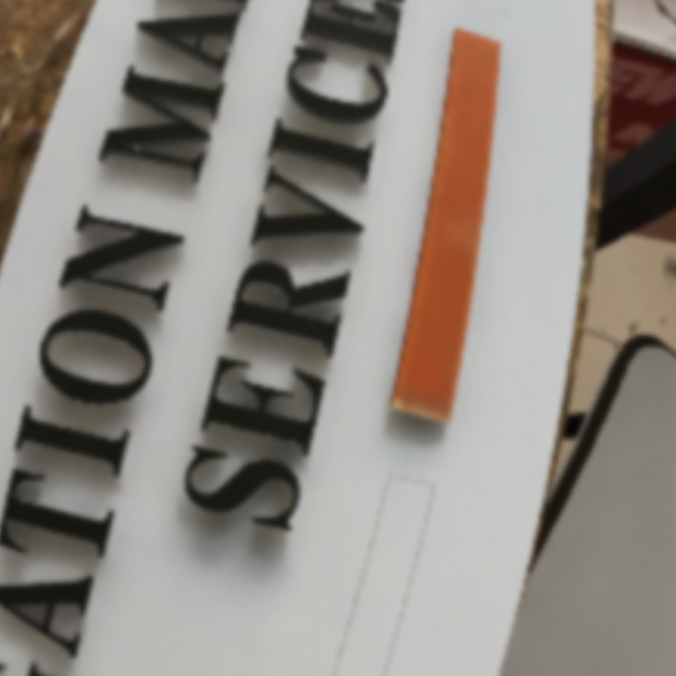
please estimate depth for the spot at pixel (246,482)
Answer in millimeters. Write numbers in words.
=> One hundred thirty-nine millimetres
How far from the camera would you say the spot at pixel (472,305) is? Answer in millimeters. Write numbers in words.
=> One hundred fifty-seven millimetres
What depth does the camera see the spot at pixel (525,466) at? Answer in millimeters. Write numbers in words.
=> One hundred fifty-four millimetres
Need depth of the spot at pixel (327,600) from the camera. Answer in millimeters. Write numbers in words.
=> One hundred forty-one millimetres
